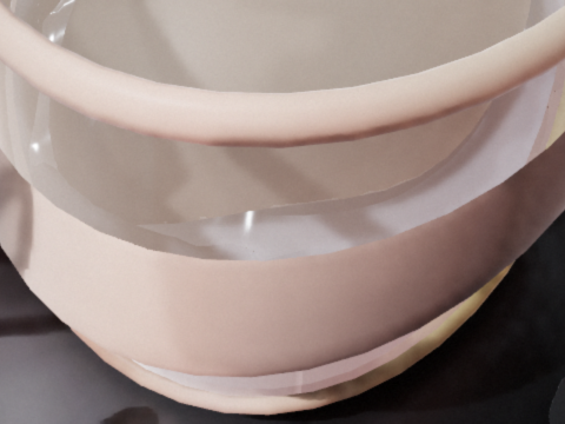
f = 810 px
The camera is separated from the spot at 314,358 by 110mm.
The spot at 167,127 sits 87mm from the camera.
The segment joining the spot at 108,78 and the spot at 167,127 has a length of 9mm.
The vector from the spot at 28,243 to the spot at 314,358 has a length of 46mm.
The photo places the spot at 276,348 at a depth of 109mm.
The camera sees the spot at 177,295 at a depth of 105mm.
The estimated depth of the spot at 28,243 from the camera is 120mm.
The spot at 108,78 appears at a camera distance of 89mm.
